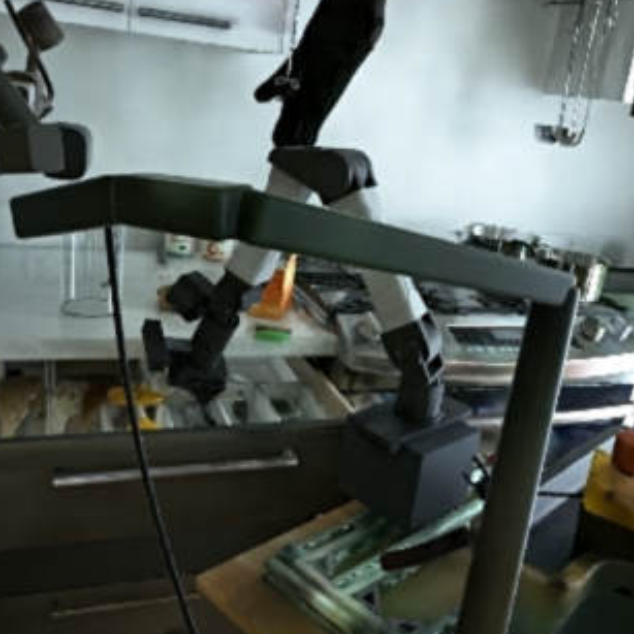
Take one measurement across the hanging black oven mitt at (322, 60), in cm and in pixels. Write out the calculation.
Actual size ≈ 13.7 cm
Edge pixels: (297, 45), (350, 78)
Apparent size = √((350 − 297)² + (78 − 45)²) = 62 px
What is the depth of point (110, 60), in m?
1.660
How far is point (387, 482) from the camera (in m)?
1.006
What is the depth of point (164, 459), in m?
1.022
